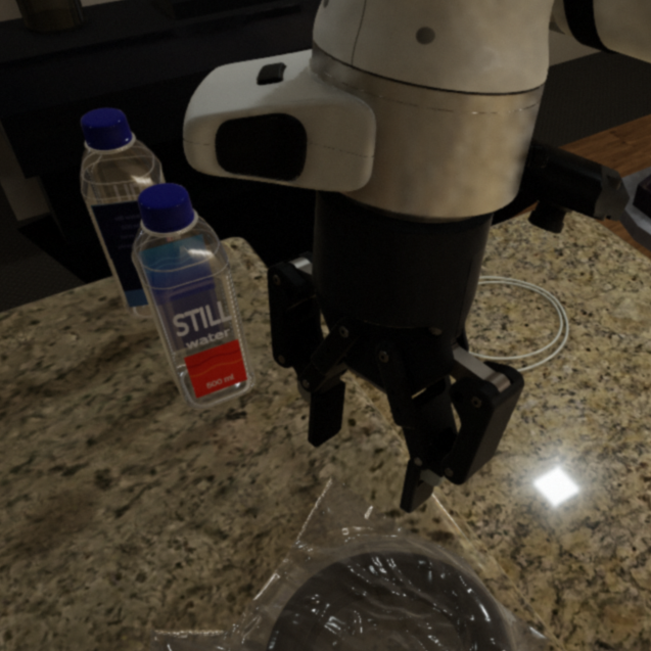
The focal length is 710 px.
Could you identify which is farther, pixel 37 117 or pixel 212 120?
pixel 37 117

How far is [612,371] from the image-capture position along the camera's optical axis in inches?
28.50

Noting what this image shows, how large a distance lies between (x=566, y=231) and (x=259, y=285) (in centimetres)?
44.4

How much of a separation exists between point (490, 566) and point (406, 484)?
0.143 meters

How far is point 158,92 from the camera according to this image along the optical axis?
81.03 inches

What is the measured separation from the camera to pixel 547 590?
559 mm

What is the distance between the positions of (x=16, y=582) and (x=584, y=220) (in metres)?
0.757

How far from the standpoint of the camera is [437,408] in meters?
0.342

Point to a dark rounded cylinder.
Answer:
(43, 2)

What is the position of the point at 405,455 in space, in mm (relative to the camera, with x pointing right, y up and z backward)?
(61, -98, -531)

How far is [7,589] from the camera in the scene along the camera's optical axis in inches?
19.15

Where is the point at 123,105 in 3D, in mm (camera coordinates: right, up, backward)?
(-520, 580, -2037)

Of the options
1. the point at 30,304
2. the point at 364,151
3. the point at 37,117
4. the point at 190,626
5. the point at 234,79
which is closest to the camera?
the point at 364,151

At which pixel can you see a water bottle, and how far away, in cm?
(196,355), 53.7 cm

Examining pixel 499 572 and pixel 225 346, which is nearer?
pixel 499 572

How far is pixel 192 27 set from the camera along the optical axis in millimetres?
2061

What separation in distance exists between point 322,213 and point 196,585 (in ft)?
0.952

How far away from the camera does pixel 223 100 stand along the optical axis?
0.263 meters

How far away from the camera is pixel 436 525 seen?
48.5 cm
